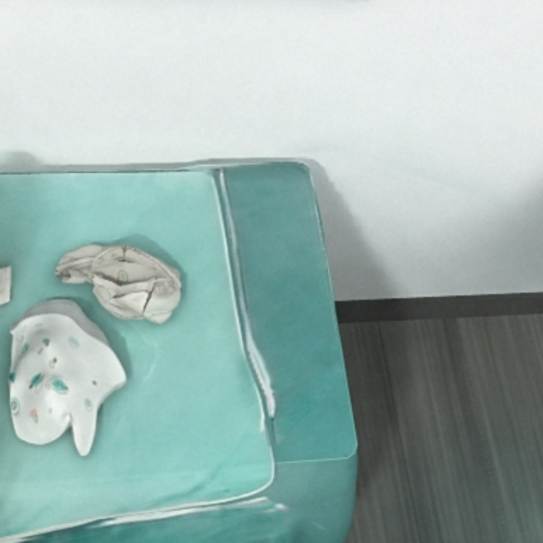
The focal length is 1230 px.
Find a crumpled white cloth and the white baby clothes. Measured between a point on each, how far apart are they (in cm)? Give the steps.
Crumpled white cloth: pixel (148, 298), depth ≈ 196.0 cm
White baby clothes: pixel (72, 393), depth ≈ 184.2 cm
Offset in the image plane ≈ 17.1 cm
Depth offset = 196.0 - 184.2 = 11.8 cm
Total distance = sqrt(offset in the image plane^2 + depth offset^2) = sqrt(17.1^2 + 11.8^2) = 20.8 cm
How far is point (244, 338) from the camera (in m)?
2.014
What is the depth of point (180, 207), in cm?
212.1
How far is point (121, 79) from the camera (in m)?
2.028
